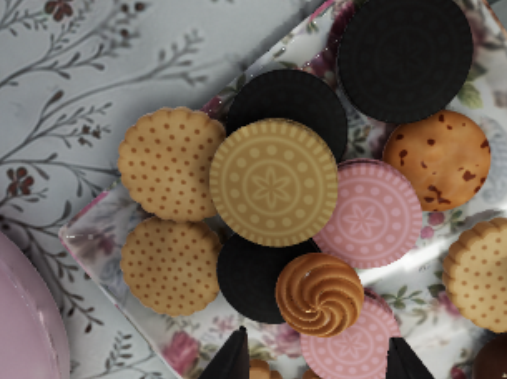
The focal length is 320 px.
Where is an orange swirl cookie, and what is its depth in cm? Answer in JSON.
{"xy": [326, 301], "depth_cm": 12.9}
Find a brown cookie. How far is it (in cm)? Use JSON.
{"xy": [443, 152], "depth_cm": 12.4}
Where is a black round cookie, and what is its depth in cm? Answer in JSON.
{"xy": [414, 68], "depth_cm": 11.8}
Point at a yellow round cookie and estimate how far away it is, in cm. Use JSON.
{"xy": [482, 293], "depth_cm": 13.5}
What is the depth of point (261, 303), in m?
0.14
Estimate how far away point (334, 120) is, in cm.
12.2
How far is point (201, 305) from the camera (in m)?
0.15
